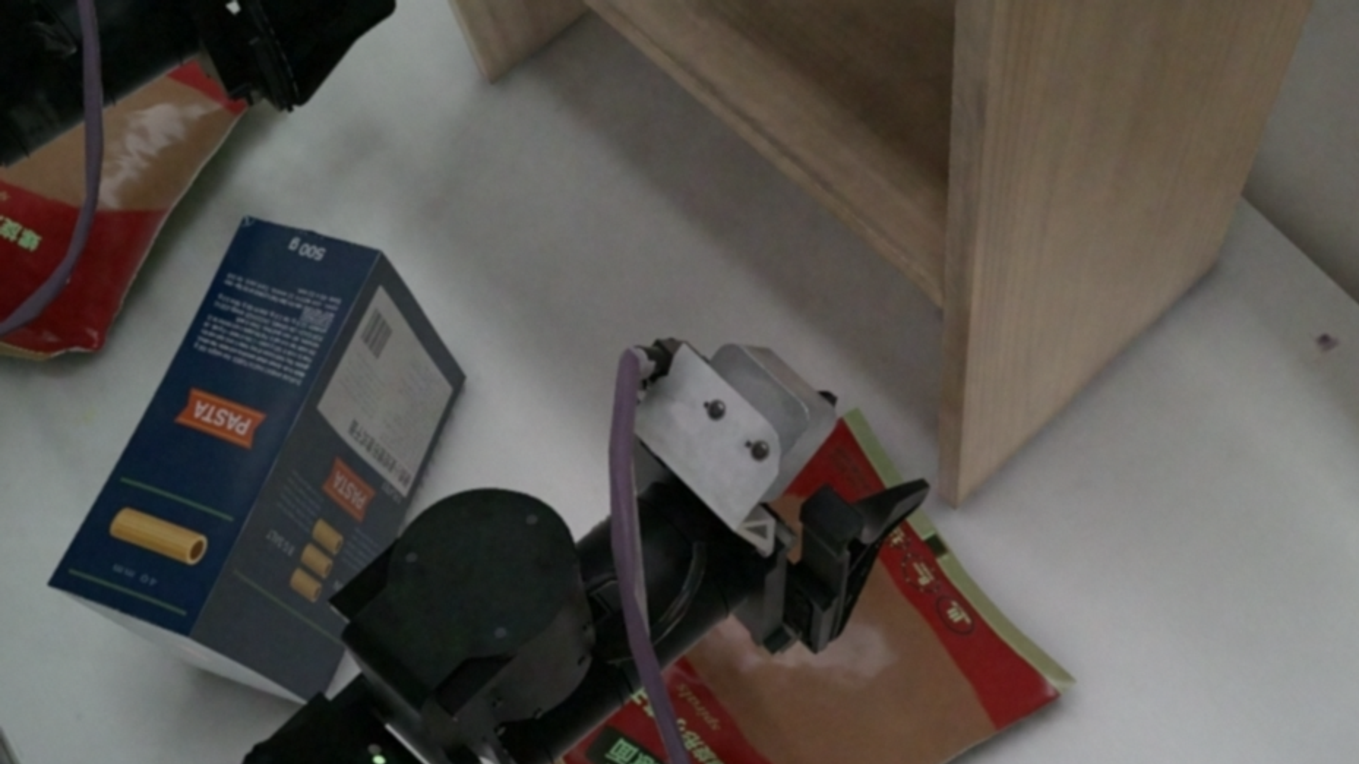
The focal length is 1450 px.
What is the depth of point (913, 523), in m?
0.717
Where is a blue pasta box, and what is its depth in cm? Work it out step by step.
Pixel: (236, 548)
Edges: (177, 656), (389, 260)
Span in pixels = sqrt((389 - 177)^2 + (656 - 260)^2) = 449 px
Actual span ≈ 20.7 cm
Depth = focal length * actual span / span in pixels = 1450 * 20.7 / 449 = 66.8 cm
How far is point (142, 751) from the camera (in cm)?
74.9
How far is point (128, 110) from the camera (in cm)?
83.4
